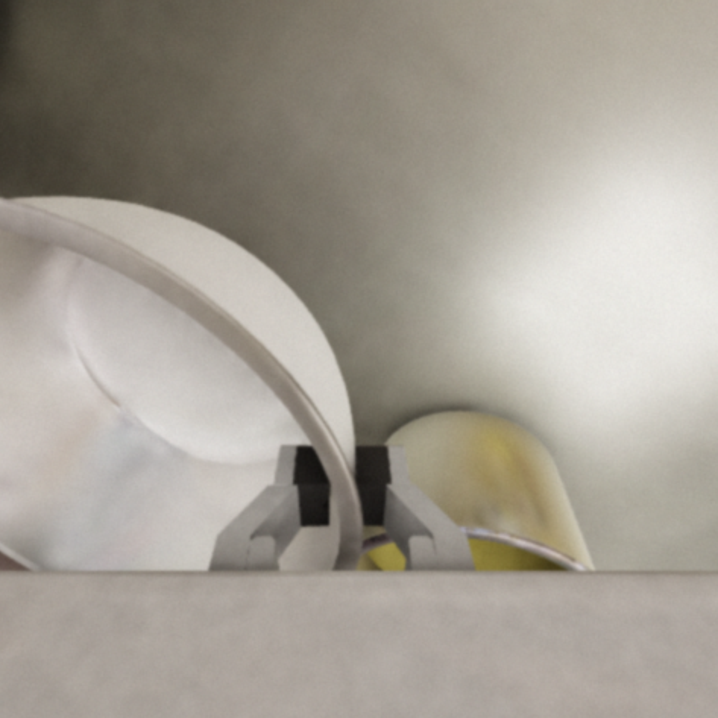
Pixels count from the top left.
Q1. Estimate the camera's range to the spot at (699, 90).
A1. I'd estimate 164 mm.

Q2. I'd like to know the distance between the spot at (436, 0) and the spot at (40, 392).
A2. The distance is about 202 mm.

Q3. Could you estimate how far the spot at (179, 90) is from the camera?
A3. Roughly 190 mm from the viewpoint.

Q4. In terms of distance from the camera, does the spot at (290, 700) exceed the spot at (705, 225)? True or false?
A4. false

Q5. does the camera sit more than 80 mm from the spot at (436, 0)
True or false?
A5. true

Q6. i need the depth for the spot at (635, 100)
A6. Somewhere near 168 mm.

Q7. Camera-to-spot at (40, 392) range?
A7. About 178 mm from the camera.

